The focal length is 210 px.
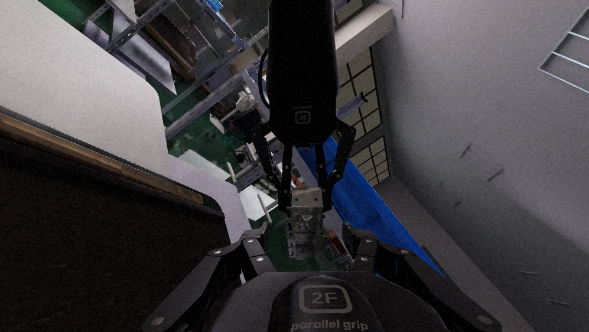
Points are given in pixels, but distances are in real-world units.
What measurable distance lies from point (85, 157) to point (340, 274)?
0.42 meters

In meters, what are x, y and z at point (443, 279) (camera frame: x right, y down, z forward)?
(0.068, 0.051, 0.092)

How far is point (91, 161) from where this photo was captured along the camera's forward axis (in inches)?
12.95

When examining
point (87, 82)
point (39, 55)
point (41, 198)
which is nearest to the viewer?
point (41, 198)

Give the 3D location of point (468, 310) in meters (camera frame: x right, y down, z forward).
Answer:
(0.063, 0.052, 0.073)

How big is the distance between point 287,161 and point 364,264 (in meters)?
0.14

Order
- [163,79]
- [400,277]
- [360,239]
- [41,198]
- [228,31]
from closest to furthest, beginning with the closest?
[400,277], [360,239], [41,198], [228,31], [163,79]

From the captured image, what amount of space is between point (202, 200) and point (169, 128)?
0.30 m

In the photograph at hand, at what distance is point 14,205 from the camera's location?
23.1 centimetres

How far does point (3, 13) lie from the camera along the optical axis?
1.313 ft

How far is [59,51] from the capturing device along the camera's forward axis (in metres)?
0.46

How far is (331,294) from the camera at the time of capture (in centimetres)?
6.4

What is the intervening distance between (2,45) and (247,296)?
614 mm

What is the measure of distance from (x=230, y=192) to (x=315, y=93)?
810mm

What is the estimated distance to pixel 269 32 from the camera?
219 millimetres

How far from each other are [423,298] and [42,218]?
0.38 metres

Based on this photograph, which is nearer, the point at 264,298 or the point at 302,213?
the point at 264,298

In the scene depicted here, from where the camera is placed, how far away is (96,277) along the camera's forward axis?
254 mm

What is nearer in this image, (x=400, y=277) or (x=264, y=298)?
(x=264, y=298)

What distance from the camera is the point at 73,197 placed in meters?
0.28

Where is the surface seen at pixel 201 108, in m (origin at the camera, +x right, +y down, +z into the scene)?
(-0.282, -0.178, 0.635)

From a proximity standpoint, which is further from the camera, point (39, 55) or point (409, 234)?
point (39, 55)

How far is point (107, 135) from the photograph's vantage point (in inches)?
17.18
